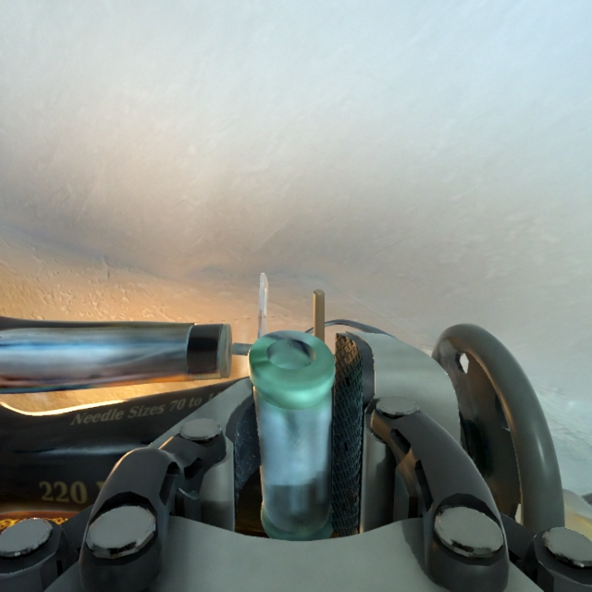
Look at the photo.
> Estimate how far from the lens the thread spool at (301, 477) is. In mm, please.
about 120 millimeters
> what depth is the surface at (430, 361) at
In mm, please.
about 100 millimeters
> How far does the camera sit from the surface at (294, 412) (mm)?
about 111 millimeters
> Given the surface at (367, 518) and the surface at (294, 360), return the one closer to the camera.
the surface at (367, 518)
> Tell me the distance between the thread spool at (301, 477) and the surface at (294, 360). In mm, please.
about 31 millimeters
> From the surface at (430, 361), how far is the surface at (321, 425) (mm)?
about 34 millimeters
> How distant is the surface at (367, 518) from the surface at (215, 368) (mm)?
about 174 millimeters
